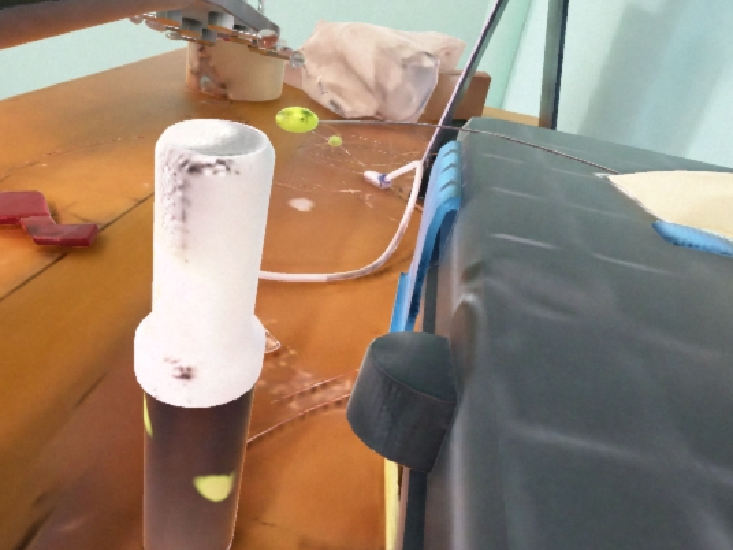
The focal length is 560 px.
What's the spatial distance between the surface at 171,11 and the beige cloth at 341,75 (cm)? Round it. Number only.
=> 17
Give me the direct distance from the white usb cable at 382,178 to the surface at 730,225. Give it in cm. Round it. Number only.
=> 29
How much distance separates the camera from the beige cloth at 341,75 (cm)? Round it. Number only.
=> 55
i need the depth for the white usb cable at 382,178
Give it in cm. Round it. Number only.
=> 39
